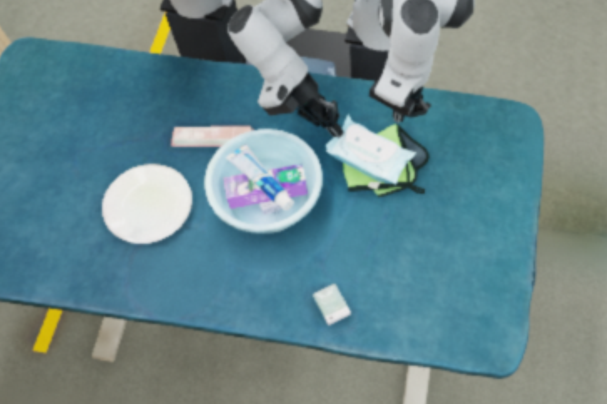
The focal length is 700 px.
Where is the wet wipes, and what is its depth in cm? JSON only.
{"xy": [383, 157], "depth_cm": 159.2}
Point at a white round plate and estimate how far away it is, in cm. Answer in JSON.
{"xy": [142, 189], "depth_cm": 164.1}
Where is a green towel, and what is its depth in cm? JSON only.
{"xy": [397, 132], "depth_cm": 167.4}
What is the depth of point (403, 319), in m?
1.516
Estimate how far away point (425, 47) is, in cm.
128.5
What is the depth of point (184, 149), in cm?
168.9
